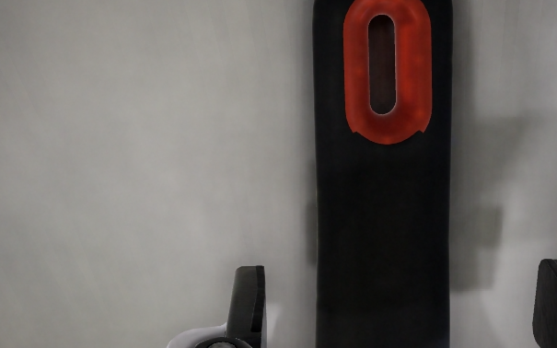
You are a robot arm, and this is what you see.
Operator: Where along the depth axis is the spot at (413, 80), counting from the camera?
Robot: 15.9 cm
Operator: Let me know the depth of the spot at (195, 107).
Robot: 17.9 cm
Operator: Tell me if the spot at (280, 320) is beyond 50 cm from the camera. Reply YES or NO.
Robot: NO
